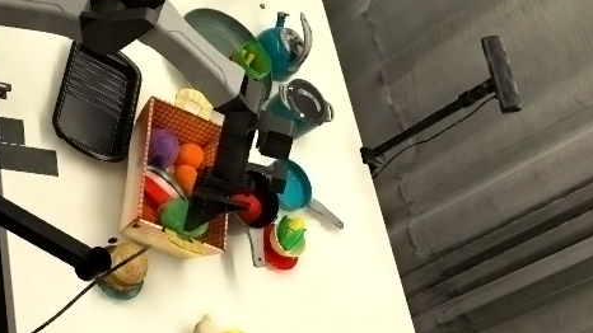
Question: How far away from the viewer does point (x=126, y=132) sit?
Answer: 5.7 ft

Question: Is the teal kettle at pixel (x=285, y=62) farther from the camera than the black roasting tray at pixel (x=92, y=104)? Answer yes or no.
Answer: Yes

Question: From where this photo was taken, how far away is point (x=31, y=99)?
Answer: 5.4 ft

